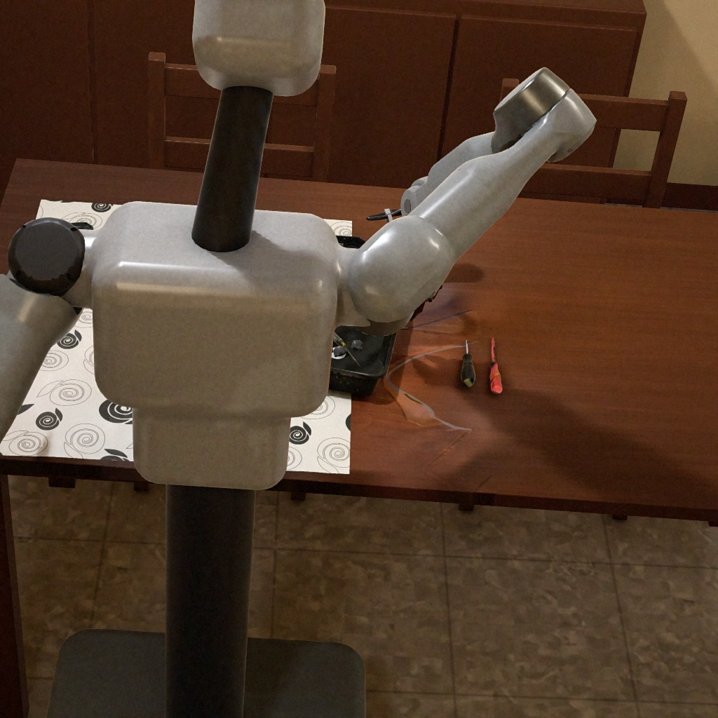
What is the distance between the point at (117, 218) and the chair located at (553, 181), measured point to point? Round it. Write numbers in words.
one hundred sixty-three centimetres
Range to the chair located at (553, 181)? Round it. Write numbers in words.
three hundred thirty-nine centimetres
Determine the distance from the point at (597, 536) to the point at (313, 701). Round it. Write numbers in words.
one hundred centimetres
what's the real distance the point at (197, 662) to the point at (611, 238)
Round it. Write numbers in words.
one hundred twenty-four centimetres
I need to know: is the point at (572, 186) over 810 centimetres from the camera? (Y/N)
N
please estimate depth for the point at (454, 143)
Round it. Write numbers in words.
three hundred ninety-one centimetres
